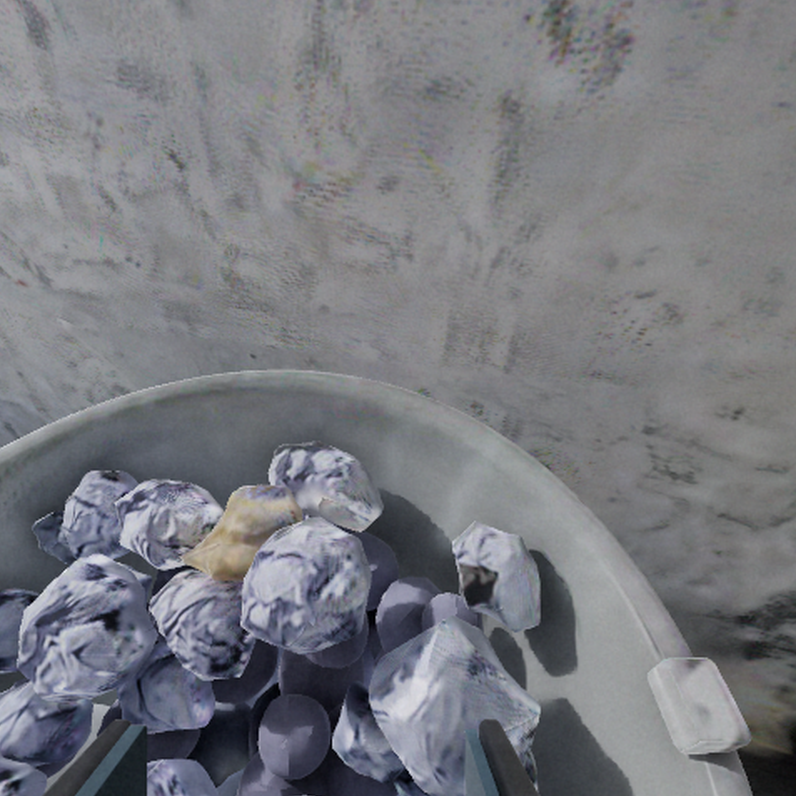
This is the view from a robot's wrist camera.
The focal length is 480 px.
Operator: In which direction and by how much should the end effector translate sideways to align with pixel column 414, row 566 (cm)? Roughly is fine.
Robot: right 4 cm
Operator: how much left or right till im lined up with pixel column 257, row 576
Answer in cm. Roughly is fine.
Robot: left 2 cm
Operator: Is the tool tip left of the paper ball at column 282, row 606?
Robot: no
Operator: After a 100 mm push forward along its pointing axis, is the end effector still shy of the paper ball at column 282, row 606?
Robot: no
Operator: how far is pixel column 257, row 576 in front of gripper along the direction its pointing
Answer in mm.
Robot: 64 mm
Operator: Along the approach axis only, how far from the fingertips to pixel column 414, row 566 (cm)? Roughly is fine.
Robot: 19 cm
